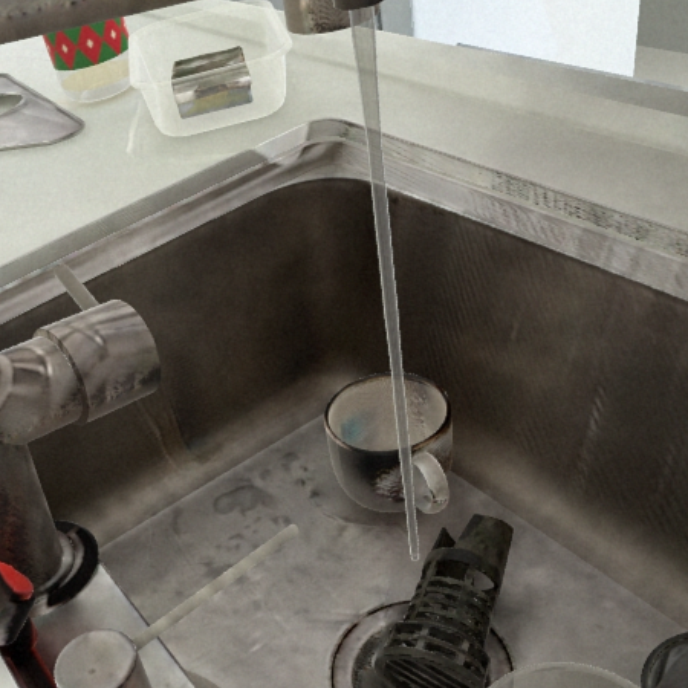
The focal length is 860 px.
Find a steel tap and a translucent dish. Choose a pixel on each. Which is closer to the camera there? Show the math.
Steel tap: at (40, 386), depth ~ 35.5 cm
Translucent dish: at (147, 45), depth ~ 79.0 cm
Compare the depths: 35.5 < 79.0
Answer: steel tap
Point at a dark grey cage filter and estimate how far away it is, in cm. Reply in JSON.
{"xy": [494, 546], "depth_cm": 56.1}
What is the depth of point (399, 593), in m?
0.609
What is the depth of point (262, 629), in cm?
61.0
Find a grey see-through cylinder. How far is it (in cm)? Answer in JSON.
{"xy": [685, 675], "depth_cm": 46.7}
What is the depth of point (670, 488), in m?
0.543
